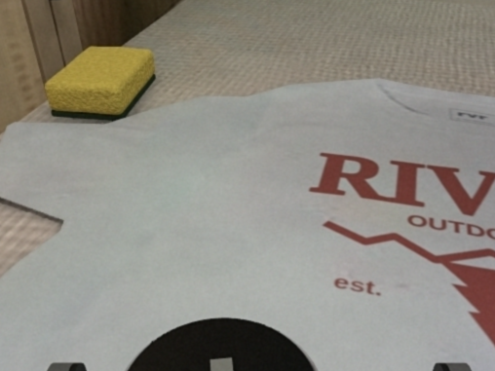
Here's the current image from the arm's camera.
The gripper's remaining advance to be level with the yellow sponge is 34 cm.
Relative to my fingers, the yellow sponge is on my left.
